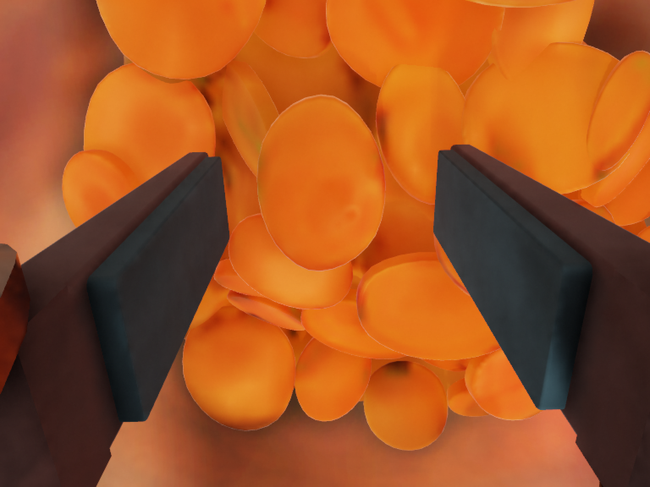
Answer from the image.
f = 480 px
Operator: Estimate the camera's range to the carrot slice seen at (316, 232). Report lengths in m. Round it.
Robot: About 0.13 m
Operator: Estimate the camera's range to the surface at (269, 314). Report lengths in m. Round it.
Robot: About 0.16 m
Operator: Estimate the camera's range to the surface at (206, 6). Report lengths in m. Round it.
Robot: About 0.13 m
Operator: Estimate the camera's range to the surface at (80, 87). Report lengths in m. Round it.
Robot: About 0.15 m
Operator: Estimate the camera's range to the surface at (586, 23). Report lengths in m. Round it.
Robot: About 0.13 m
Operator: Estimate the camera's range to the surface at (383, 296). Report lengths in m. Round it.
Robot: About 0.13 m
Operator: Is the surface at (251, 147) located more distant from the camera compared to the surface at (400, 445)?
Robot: No
